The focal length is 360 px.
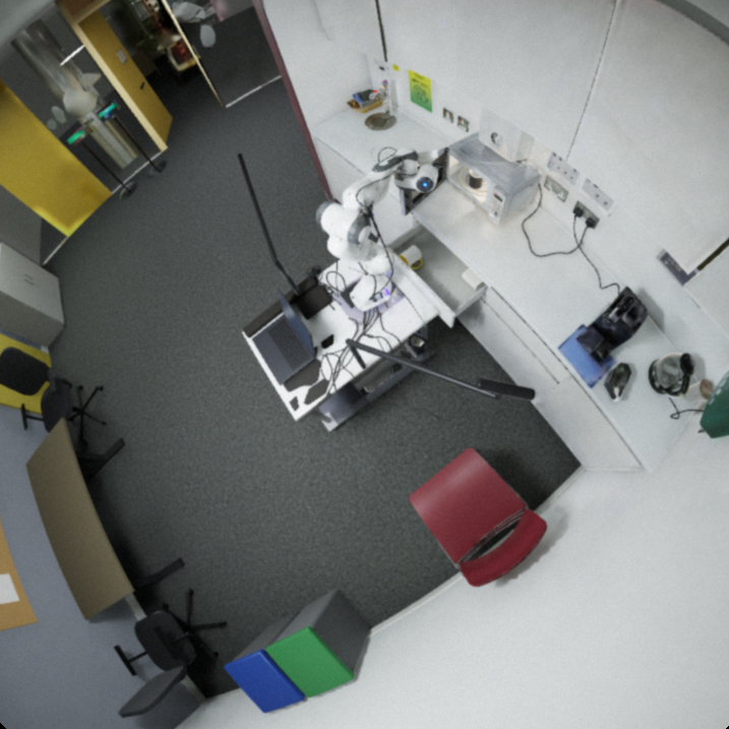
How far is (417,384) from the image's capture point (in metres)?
2.453

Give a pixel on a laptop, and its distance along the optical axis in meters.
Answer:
(279, 338), 1.851 meters

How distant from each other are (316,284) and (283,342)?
36.4cm

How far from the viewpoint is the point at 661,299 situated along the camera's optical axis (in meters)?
1.288

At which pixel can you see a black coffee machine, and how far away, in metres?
[621, 308], 1.239 metres

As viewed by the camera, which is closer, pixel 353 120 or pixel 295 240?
pixel 353 120

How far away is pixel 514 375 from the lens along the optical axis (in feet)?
7.020

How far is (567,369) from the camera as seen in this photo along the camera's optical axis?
1.517 meters

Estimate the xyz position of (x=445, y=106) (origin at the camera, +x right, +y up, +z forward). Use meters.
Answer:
(0.475, 1.502, 1.668)

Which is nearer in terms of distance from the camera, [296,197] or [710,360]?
[710,360]

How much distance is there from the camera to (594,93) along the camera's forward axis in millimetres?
699

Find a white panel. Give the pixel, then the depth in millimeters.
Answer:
(519, 48), 780 millimeters

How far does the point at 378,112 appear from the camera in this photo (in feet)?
6.780

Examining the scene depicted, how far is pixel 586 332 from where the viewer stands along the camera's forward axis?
4.828ft

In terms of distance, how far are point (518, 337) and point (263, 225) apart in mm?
1414

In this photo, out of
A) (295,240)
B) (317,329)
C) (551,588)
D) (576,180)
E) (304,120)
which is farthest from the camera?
(295,240)

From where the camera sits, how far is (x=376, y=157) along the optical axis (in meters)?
1.938

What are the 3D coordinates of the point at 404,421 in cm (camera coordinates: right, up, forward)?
(26.9, -38.8, 240.2)

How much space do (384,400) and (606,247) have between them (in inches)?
66.74

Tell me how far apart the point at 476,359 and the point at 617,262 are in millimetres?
1209
